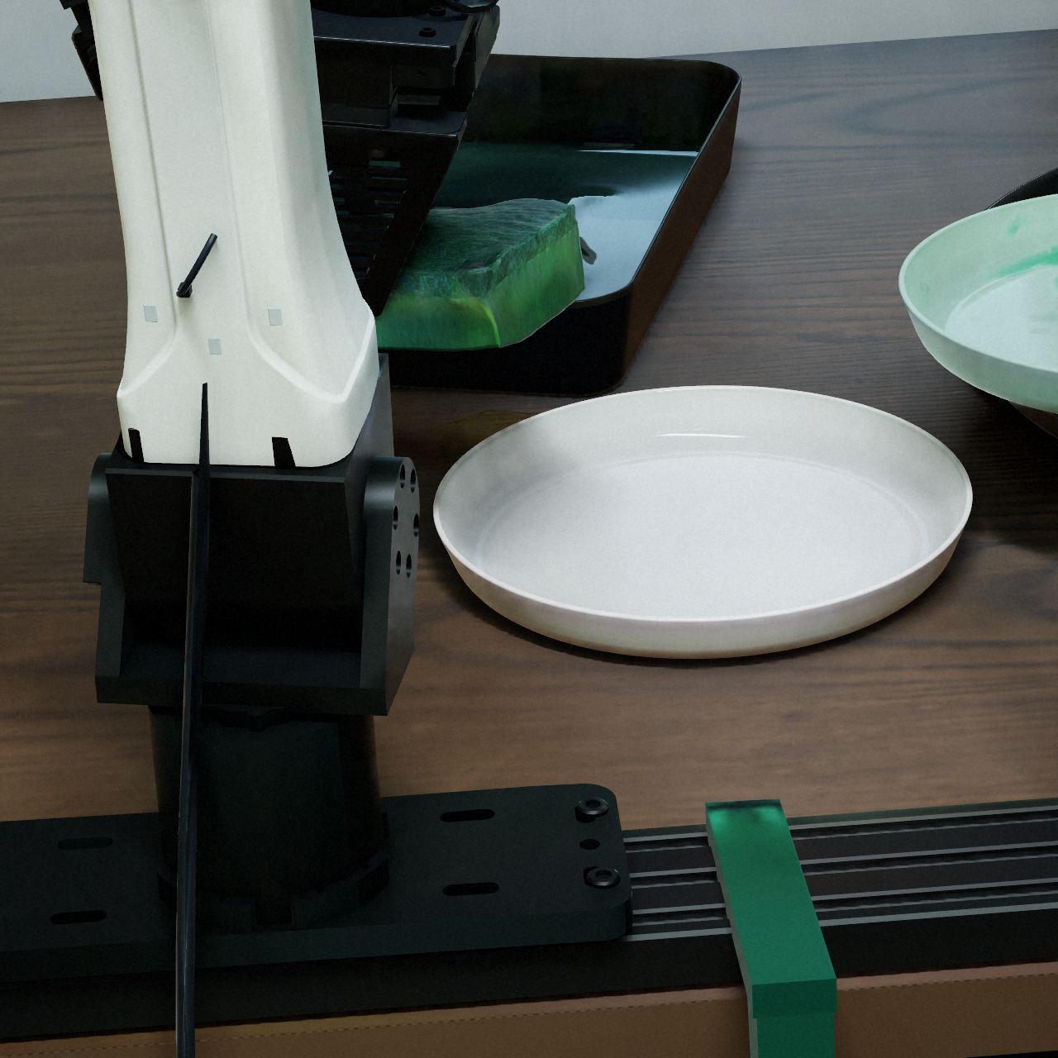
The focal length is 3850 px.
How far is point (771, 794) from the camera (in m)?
1.18
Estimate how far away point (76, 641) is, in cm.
129.7
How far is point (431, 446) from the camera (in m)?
1.42
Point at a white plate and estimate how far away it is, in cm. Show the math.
Location: (834, 544)
Edge pixels: (434, 521), (966, 521)
Apparent size = 966 - 434 = 532 px
True size ≈ 18.3 cm
Distance from the camera = focal length × true size / apparent size = 3850 × 18.3 / 532 = 132.4 cm
